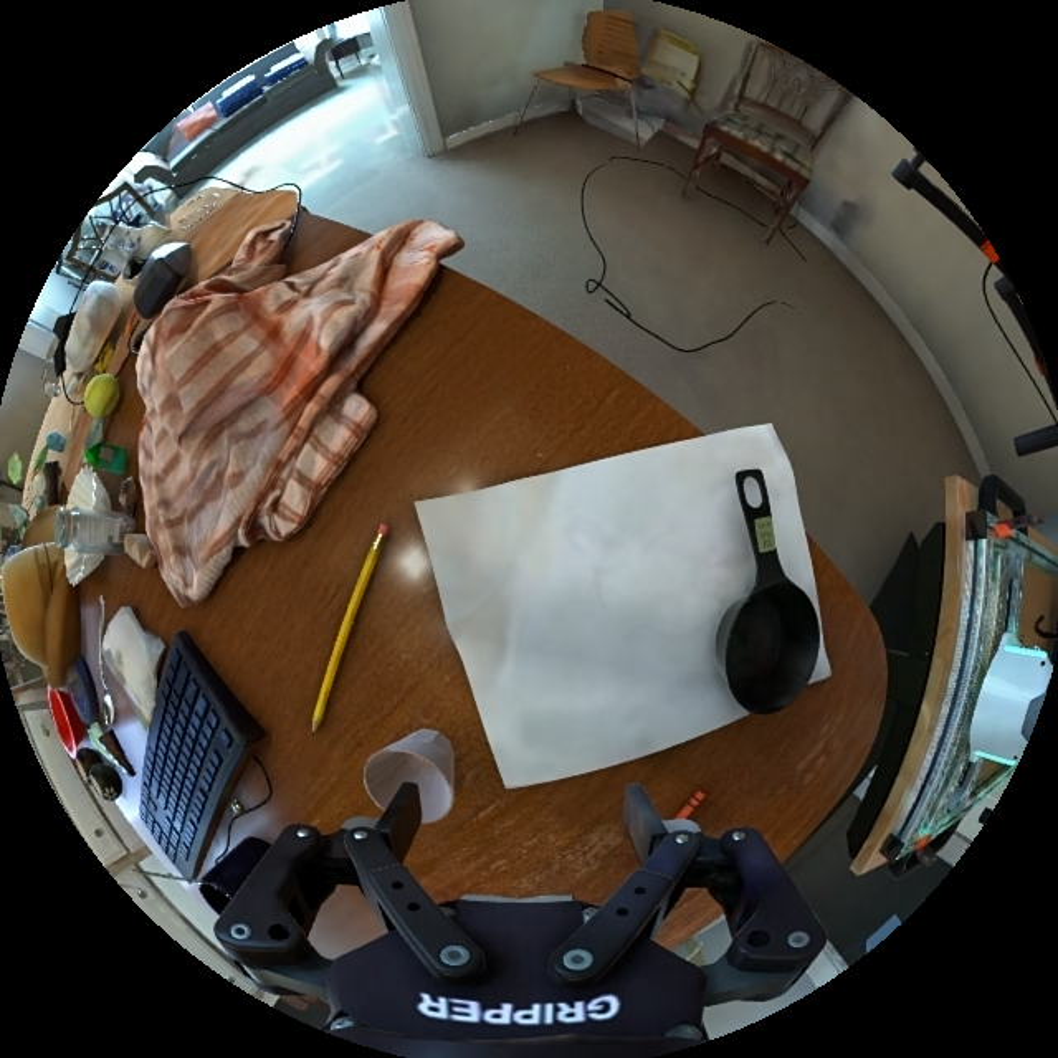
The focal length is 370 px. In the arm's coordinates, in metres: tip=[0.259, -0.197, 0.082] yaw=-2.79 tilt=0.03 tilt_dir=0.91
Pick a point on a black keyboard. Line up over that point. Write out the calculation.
Black keyboard: at (187, 710)
Where the gripper would land: (528, 710)
Error right in the image ≈ -0.323 m
Error up in the image ≈ -0.049 m
Image right, in the arm's axes = (cos(yaw), sin(yaw)) = (cos(-2.79), sin(-2.79)) = (-0.939, -0.344)
Image up, in the arm's axes = (-sin(yaw), cos(yaw)) = (0.344, -0.939)
Move = error right × image right + error up × image up = -0.323 × (-0.939, -0.344) + (-0.049) × (0.344, -0.939) = (0.286, 0.157) m
Goal = tip + move = (0.259, -0.197) + (0.286, 0.157) = (0.545, -0.040) m
Length of the move = √(0.286² + 0.157²) = 0.326 m
Lined up already (within 0.02 m)? 0.326 ≥ 0.02, so no
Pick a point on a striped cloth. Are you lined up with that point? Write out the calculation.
Striped cloth: at (227, 347)
Where the gripper would land: (528, 710)
Error right in the image ≈ -0.225 m
Error up in the image ≈ 0.255 m
Image right, in the arm's axes = (cos(yaw), sin(yaw)) = (cos(-2.79), sin(-2.79)) = (-0.939, -0.344)
Image up, in the arm's axes = (-sin(yaw), cos(yaw)) = (0.344, -0.939)
Move = error right × image right + error up × image up = -0.225 × (-0.939, -0.344) + 0.255 × (0.344, -0.939) = (0.299, -0.162) m
Goal = tip + move = (0.259, -0.197) + (0.299, -0.162) = (0.558, -0.359) m
Length of the move = √(0.299² + (-0.162)²) = 0.340 m
Lined up (within 0.02 m)? 0.340 ≥ 0.02, so no
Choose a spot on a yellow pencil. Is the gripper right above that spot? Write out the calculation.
Yellow pencil: at (333, 663)
Where the gripper would land: (528, 710)
Error right in the image ≈ -0.144 m
Error up in the image ≈ 0.025 m
Image right, in the arm's axes = (cos(yaw), sin(yaw)) = (cos(-2.79), sin(-2.79)) = (-0.939, -0.344)
Image up, in the arm's axes = (-sin(yaw), cos(yaw)) = (0.344, -0.939)
Move = error right × image right + error up × image up = -0.144 × (-0.939, -0.344) + 0.025 × (0.344, -0.939) = (0.144, 0.026) m
Goal = tip + move = (0.259, -0.197) + (0.144, 0.026) = (0.403, -0.171) m
Length of the move = √(0.144² + 0.026²) = 0.146 m
Lined up (within 0.02 m)? 0.146 ≥ 0.02, so no
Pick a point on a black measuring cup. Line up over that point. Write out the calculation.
Black measuring cup: at (787, 643)
Where the gripper would land: (528, 710)
Error right in the image ≈ 0.194 m
Error up in the image ≈ 0.038 m
Image right, in the arm's axes = (cos(yaw), sin(yaw)) = (cos(-2.79), sin(-2.79)) = (-0.939, -0.344)
Image up, in the arm's axes = (-sin(yaw), cos(yaw)) = (0.344, -0.939)
Move = error right × image right + error up × image up = 0.194 × (-0.939, -0.344) + 0.038 × (0.344, -0.939) = (-0.169, -0.102) m
Goal = tip + move = (0.259, -0.197) + (-0.169, -0.102) = (0.090, -0.299) m
Length of the move = √((-0.169)² + (-0.102)²) = 0.197 m
Lined up already (within 0.02 m)? 0.197 ≥ 0.02, so no
